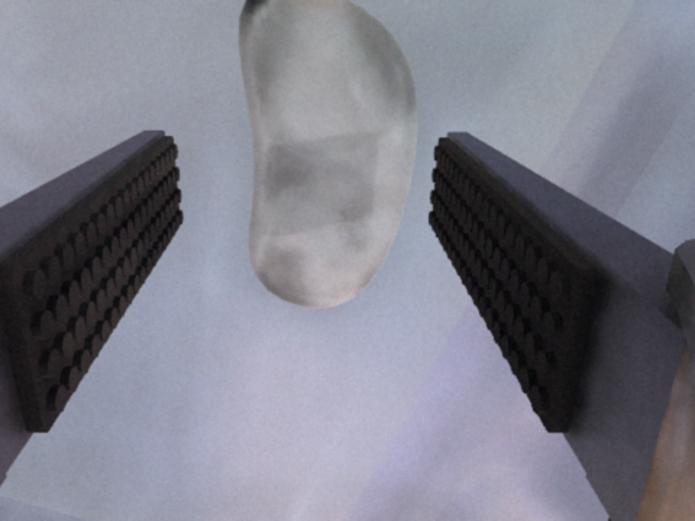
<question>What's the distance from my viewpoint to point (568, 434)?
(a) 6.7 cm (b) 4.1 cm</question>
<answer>a</answer>
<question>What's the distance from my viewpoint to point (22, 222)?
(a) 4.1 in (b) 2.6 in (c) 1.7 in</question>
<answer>b</answer>
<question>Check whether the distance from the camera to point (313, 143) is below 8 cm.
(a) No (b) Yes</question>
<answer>a</answer>
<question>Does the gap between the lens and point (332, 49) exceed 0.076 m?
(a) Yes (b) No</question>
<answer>a</answer>
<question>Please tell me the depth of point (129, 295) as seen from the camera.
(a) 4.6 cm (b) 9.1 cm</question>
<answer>b</answer>
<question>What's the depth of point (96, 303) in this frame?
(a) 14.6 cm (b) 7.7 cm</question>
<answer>b</answer>
